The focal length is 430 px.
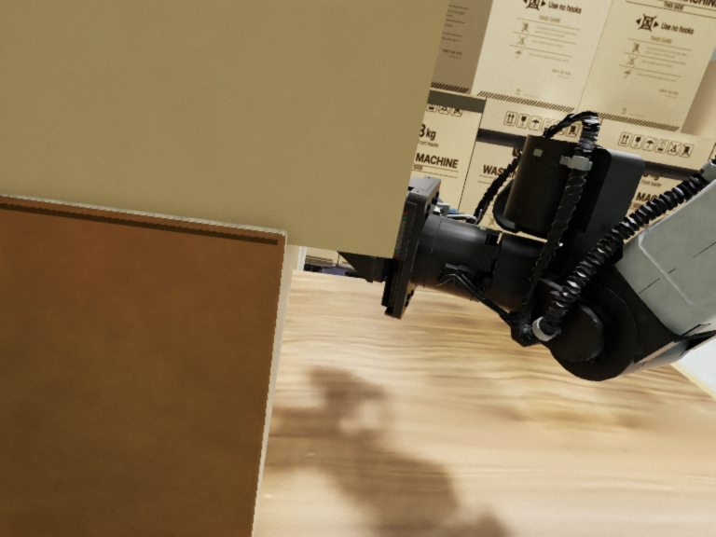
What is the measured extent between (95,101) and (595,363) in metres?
0.28

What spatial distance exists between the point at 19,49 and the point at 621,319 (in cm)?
30.2

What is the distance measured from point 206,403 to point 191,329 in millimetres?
45

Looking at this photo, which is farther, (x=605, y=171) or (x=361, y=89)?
(x=605, y=171)

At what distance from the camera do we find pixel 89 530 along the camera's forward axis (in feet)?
0.85

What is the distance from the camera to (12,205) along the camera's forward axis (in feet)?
0.62

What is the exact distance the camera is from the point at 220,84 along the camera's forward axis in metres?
0.18

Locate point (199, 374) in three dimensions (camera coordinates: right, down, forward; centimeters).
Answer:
(-8.3, 5.5, 22.6)

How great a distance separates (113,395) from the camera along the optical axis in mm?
227

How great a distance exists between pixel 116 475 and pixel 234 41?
0.779ft

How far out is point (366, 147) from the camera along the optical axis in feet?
0.65

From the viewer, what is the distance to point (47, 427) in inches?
9.07

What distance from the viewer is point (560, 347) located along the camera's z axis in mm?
247

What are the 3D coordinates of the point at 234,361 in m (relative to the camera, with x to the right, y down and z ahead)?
(-0.064, 0.048, 0.225)

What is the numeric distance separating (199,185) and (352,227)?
73 millimetres

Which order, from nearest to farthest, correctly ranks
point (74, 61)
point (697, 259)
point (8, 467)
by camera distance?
point (74, 61) < point (697, 259) < point (8, 467)

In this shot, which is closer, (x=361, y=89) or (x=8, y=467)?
(x=361, y=89)

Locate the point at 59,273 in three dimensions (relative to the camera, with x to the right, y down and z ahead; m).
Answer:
(-0.139, 0.002, 0.201)

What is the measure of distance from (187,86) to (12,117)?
0.239 feet

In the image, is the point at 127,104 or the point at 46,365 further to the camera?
the point at 46,365

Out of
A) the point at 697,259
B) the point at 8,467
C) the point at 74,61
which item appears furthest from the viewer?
the point at 8,467

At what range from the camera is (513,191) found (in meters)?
0.30

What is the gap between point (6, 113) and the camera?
17.8 centimetres
